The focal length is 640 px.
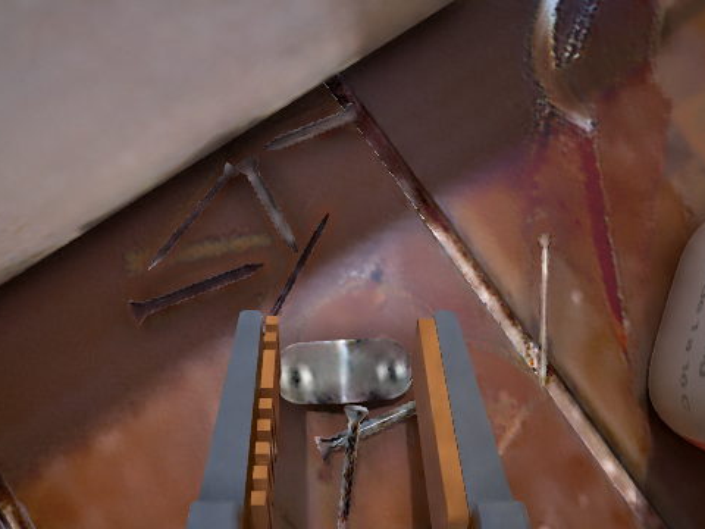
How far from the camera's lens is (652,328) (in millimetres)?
171

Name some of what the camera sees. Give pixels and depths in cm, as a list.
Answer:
- dark nail (276, 309): 16.5 cm
- silver bracket (375, 372): 15.9 cm
- dull screw (260, 188): 16.8 cm

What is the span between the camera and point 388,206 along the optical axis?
173 mm

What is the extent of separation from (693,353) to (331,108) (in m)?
0.11

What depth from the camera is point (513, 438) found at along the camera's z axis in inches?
6.50

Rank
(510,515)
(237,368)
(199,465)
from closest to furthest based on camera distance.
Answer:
1. (510,515)
2. (237,368)
3. (199,465)

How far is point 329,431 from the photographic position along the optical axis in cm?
16.3

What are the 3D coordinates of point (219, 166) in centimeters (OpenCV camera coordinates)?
(-3.6, -2.6, 17.2)

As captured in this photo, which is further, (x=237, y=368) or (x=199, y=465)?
(x=199, y=465)

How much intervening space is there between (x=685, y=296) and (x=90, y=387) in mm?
150

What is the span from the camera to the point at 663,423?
16.7 cm

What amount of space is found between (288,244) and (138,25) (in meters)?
0.07

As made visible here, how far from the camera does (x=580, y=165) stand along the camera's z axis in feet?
0.58

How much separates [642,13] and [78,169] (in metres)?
0.16

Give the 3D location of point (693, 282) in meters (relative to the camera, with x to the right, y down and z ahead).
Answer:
(0.081, 0.004, 0.157)

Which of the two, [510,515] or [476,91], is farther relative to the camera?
[476,91]

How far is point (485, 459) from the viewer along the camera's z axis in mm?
96

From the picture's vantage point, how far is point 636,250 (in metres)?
0.17
